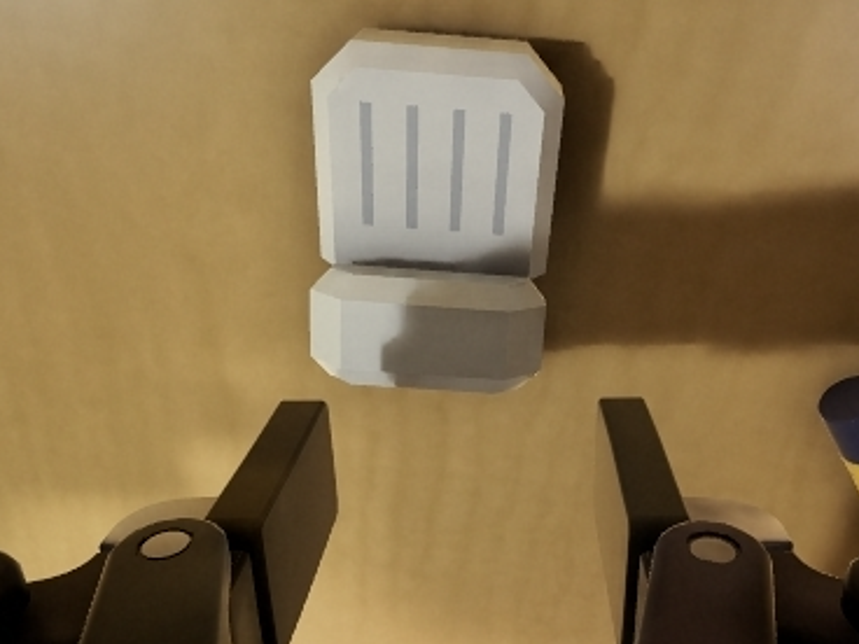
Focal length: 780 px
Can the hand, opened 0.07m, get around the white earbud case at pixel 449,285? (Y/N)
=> Y
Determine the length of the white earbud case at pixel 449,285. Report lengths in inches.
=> ~2.4in
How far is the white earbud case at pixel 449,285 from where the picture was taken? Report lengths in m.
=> ~0.140m
